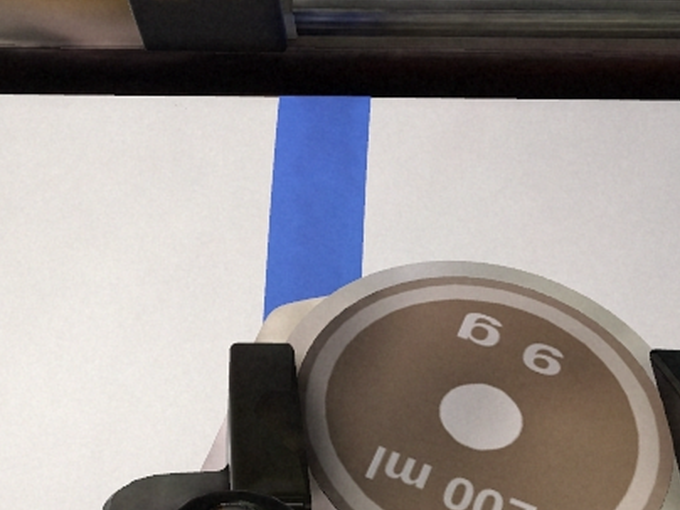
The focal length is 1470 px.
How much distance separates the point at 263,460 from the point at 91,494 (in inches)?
8.68

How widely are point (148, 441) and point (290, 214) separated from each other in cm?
6.7

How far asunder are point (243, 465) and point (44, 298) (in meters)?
0.24

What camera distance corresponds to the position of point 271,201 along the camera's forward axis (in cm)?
37.5

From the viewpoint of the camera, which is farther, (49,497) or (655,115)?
(655,115)

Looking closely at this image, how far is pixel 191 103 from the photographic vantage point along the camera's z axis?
0.39 metres

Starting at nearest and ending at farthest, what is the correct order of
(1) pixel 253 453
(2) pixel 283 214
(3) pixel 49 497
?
(1) pixel 253 453, (3) pixel 49 497, (2) pixel 283 214

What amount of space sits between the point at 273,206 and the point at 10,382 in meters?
0.08

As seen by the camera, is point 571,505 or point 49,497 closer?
point 571,505

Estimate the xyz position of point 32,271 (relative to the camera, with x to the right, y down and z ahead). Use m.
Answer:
(-0.078, 0.004, 0.371)

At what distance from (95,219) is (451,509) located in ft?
0.78

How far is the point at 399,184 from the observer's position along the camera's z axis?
1.232 ft

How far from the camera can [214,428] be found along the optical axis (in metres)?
0.35

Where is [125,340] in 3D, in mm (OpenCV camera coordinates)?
(-53, 21, 363)

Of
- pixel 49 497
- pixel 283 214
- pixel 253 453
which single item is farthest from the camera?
pixel 283 214

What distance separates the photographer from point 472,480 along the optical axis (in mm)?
156

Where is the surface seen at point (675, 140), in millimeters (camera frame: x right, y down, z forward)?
(84, -29, 377)

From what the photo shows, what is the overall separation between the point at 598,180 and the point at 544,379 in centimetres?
21.5

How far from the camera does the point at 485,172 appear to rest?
376 mm

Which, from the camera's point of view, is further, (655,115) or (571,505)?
(655,115)

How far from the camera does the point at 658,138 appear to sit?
0.38 metres

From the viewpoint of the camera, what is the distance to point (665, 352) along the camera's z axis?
0.17 meters

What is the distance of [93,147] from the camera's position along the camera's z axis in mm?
383
